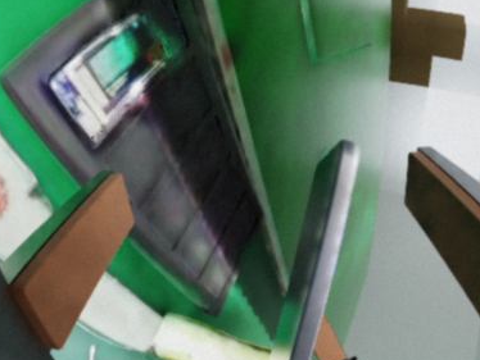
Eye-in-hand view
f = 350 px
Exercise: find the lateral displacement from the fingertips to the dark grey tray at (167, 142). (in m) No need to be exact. left by 0.12
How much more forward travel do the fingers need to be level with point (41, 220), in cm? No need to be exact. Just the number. 14
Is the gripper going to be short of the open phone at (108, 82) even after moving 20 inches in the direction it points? No.
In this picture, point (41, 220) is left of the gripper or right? left
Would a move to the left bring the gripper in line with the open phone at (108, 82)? Yes.
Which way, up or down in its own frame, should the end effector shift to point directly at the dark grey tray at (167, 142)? down
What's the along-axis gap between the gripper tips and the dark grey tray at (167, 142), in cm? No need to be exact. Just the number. 30
